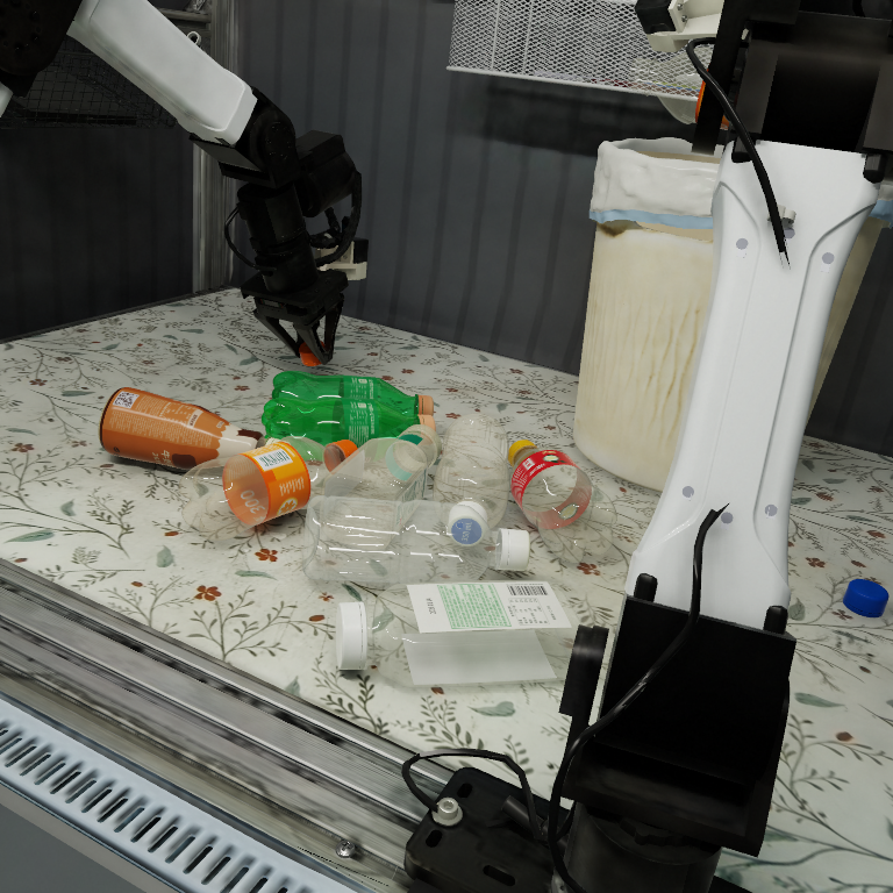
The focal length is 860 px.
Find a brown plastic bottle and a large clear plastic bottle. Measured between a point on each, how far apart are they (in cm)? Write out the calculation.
Brown plastic bottle: at (186, 429), depth ≈ 73.2 cm
Large clear plastic bottle: at (447, 528), depth ≈ 60.2 cm
Gap in the image plane ≈ 23.3 cm
Depth gap = 73.2 - 60.2 = 13.0 cm
Distance = √(gap in the image plane² + depth gap²) = √(23.3² + 13.0²) = 26.7 cm
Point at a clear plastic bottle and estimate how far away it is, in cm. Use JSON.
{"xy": [515, 641], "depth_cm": 52.5}
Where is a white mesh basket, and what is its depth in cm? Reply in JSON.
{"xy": [450, 69], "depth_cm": 99.3}
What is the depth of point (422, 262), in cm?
123.5
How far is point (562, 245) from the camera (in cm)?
113.5
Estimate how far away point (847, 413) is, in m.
1.03
